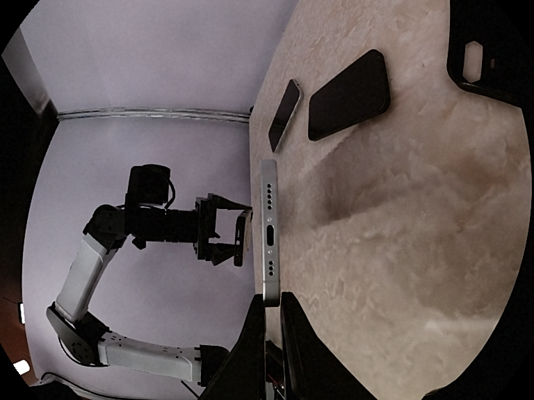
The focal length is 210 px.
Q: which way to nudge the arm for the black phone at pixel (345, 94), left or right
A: Easy: right.
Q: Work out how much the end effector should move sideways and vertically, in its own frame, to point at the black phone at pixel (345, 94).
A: You'd move 8.7 cm to the right and 10.3 cm up.
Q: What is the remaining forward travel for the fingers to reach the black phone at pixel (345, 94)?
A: 15.9 cm from the fingertips.
